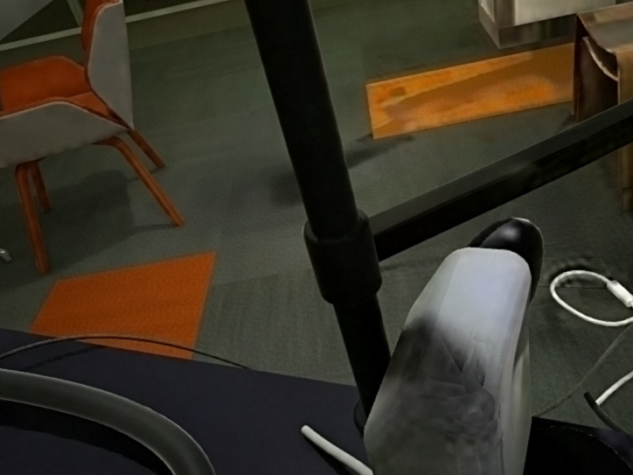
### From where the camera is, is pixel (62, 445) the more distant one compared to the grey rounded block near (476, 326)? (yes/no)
Yes

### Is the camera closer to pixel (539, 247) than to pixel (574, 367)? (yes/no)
Yes

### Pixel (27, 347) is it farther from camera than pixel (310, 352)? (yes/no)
No

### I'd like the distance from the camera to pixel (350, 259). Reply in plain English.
In camera coordinates, pixel (350, 259) has a depth of 348mm.

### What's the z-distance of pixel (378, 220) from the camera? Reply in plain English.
The distance from the camera to pixel (378, 220) is 377mm.

